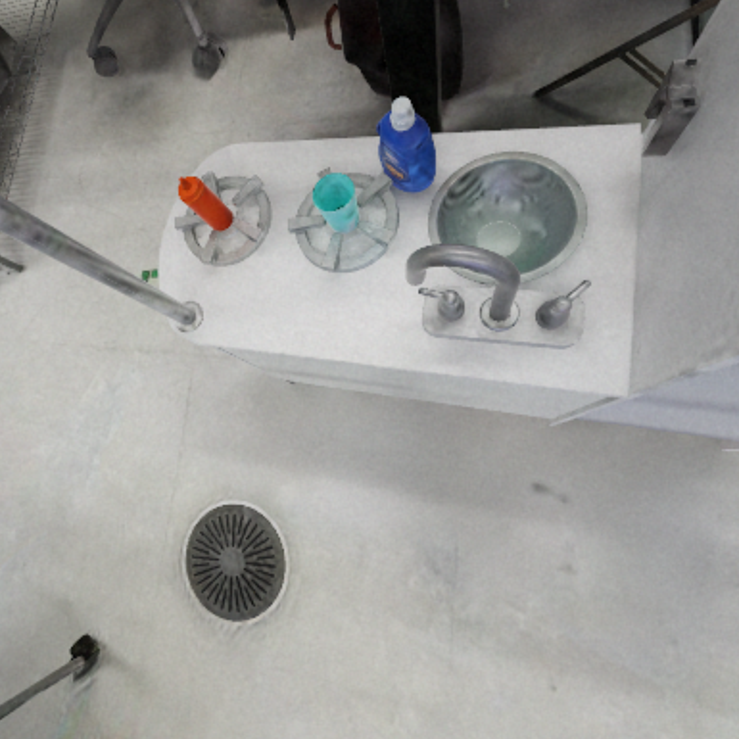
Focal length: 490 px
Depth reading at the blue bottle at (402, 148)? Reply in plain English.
Estimated at 53.0 centimeters.
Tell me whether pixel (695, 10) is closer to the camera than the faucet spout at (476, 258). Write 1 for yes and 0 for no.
0
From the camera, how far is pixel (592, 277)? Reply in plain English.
Pixel (592, 277) sits about 57.5 centimeters away.
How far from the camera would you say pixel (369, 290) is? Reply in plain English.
I'd say 60.0 centimeters.
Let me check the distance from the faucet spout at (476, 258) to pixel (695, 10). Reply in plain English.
68.5 centimeters
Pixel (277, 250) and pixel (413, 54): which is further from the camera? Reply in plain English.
Looks like pixel (413, 54).
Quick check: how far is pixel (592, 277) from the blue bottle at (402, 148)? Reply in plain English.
Around 24.3 centimeters, point to point.
